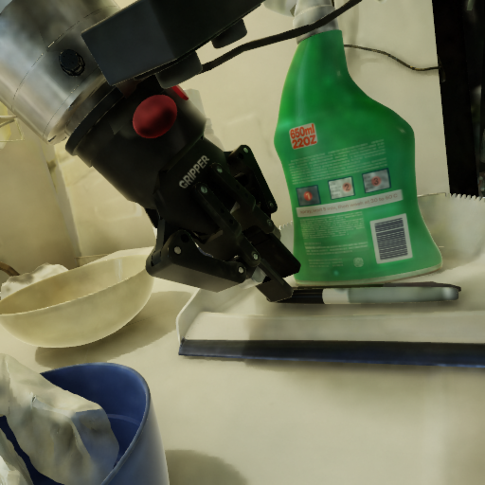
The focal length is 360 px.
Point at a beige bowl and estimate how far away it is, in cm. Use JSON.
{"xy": [126, 280], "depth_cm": 29.9}
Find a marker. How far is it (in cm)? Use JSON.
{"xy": [424, 293], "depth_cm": 23.7}
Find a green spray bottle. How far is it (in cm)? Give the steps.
Position in the image: (360, 152)
Endpoints: (282, 167), (414, 148)
Apparent size = √((414 − 282)² + (167 − 148)²) = 133 px
True size ≈ 10.2 cm
Distance = focal length × true size ÷ apparent size = 360 × 10.2 ÷ 133 = 27.6 cm
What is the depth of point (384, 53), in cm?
54.3
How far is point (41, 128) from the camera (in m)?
0.198
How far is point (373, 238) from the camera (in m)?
0.285
